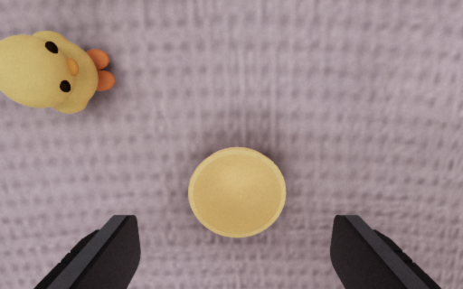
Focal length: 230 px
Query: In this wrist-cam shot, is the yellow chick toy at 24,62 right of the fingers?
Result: Nope
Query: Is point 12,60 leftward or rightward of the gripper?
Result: Left
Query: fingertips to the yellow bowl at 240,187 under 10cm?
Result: Yep
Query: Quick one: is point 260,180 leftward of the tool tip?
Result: Nope
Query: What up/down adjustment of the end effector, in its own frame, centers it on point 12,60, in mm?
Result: Up: 64mm
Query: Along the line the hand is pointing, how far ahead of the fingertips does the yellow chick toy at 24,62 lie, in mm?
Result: Approximately 7mm
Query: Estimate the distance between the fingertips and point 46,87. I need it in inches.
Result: Approximately 3.5in
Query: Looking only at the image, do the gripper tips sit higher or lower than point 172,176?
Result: Lower
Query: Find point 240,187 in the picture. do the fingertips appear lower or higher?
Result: Lower
